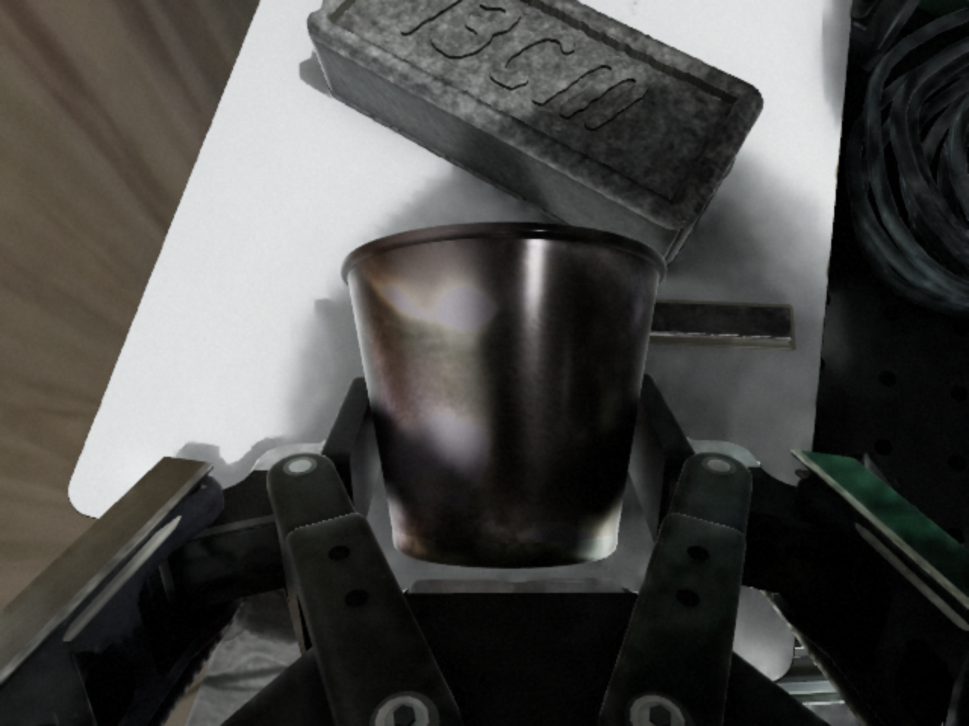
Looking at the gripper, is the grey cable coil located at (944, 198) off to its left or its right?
Right for the grey cable coil.

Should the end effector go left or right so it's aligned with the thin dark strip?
Right for the thin dark strip.

